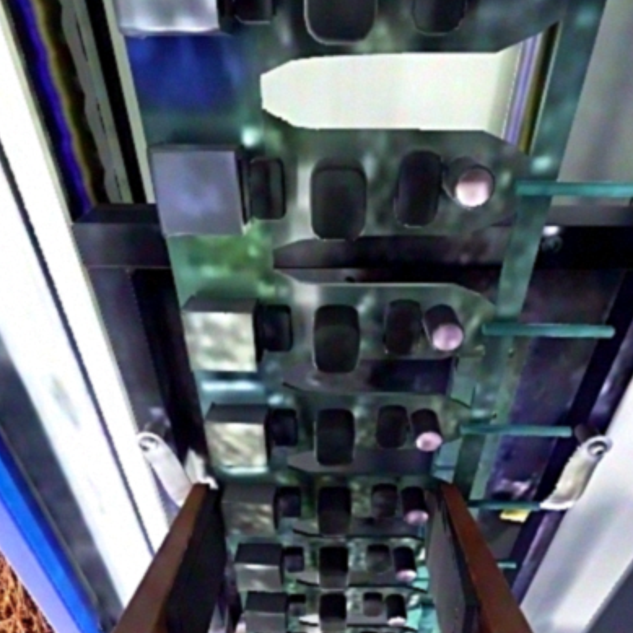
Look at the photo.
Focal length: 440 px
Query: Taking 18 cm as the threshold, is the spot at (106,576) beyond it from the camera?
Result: yes
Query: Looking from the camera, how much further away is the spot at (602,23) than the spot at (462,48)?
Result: approx. 10.4 cm
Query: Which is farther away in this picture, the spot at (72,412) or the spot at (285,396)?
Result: the spot at (72,412)
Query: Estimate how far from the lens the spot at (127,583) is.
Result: approx. 22.5 cm
